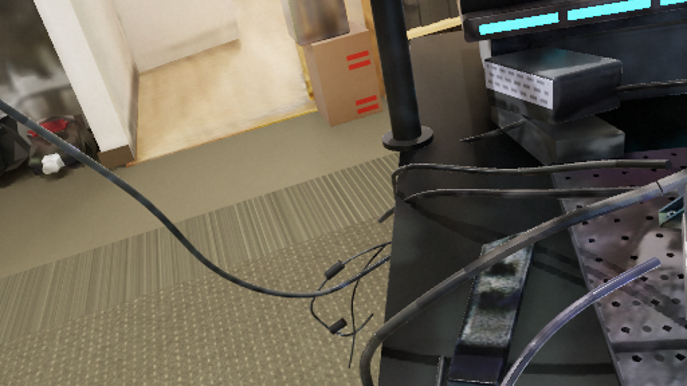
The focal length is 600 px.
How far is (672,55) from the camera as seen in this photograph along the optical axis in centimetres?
68.2

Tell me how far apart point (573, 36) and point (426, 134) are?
0.199m

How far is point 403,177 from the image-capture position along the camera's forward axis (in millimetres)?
661

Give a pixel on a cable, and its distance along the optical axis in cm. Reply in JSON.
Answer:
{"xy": [648, 264], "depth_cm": 33.2}

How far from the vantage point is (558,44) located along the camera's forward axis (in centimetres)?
69.1

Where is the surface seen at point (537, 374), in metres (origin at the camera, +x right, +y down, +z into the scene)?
(0.129, 0.121, 0.400)

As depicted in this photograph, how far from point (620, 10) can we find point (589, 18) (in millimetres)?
31

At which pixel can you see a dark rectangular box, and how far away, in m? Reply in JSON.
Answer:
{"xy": [552, 134], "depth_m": 0.600}

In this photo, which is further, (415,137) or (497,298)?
(415,137)

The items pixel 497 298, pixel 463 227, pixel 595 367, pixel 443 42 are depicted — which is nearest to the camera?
pixel 595 367

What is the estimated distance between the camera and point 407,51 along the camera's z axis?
668 mm

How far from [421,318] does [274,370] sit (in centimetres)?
109.4

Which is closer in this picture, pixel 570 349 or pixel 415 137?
pixel 570 349

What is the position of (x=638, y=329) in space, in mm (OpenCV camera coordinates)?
(196, 91, 400)

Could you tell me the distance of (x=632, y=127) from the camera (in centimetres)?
66.1

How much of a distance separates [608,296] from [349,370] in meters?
1.075

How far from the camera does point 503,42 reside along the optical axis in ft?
2.293

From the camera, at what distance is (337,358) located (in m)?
1.473

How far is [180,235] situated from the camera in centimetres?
50.7
